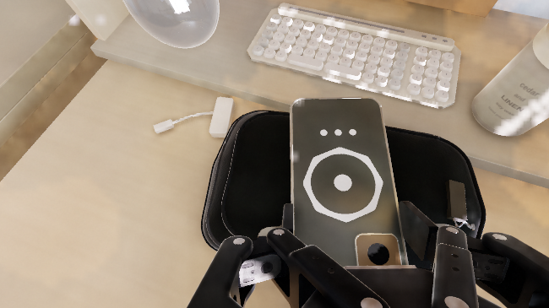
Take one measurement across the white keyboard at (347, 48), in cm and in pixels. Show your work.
Actual span ≈ 27.6 cm
Edge pixels: (260, 27), (457, 76)
Span in pixels = √((457 − 260)² + (76 − 27)²) = 203 px
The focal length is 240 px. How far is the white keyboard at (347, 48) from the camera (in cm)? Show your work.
Distance from the camera = focal length × actual span ÷ span in pixels = 240 × 27.6 ÷ 203 = 32.6 cm
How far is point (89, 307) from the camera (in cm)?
23.2
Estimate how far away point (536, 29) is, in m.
0.34
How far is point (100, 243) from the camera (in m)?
0.26
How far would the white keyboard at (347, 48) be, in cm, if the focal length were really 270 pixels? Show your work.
Distance from the camera = focal length × actual span ÷ span in pixels = 270 × 27.6 ÷ 203 = 36.7 cm
